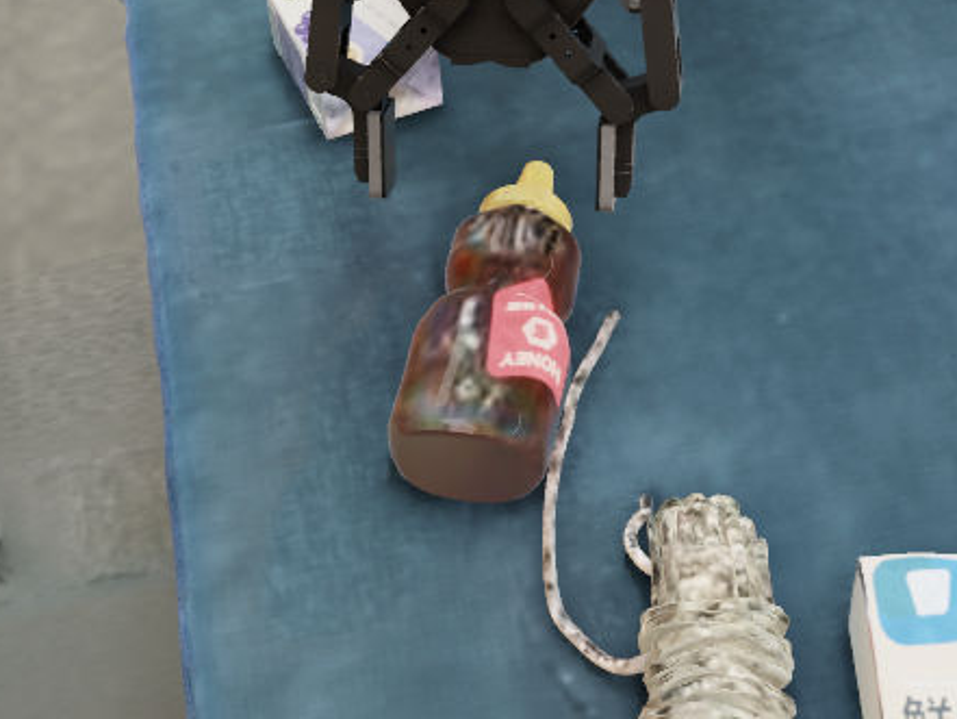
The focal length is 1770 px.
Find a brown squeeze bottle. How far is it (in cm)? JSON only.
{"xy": [491, 313], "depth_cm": 71.8}
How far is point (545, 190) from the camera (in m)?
0.778
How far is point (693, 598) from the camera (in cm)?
63.0
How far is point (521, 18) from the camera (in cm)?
67.2
